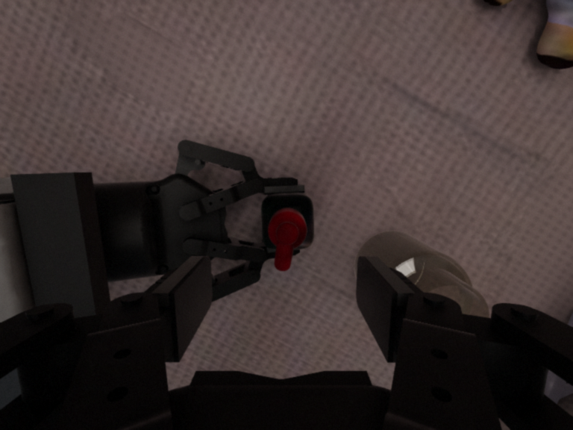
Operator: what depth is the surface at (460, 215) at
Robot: around 0.286m
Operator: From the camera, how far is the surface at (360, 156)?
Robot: around 0.277m
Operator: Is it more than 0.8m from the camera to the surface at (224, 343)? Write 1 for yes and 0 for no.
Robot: 0
